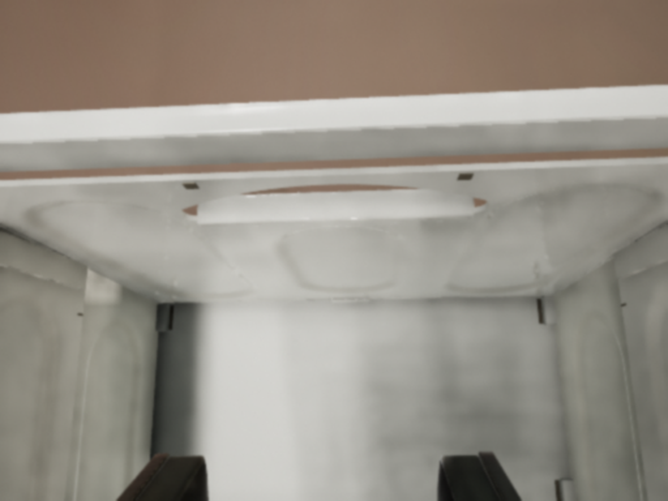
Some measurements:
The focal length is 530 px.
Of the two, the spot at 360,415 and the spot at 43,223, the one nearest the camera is the spot at 43,223.
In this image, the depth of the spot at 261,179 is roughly sixteen centimetres.
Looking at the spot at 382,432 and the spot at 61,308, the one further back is the spot at 382,432.
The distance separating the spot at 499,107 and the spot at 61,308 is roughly twenty centimetres.
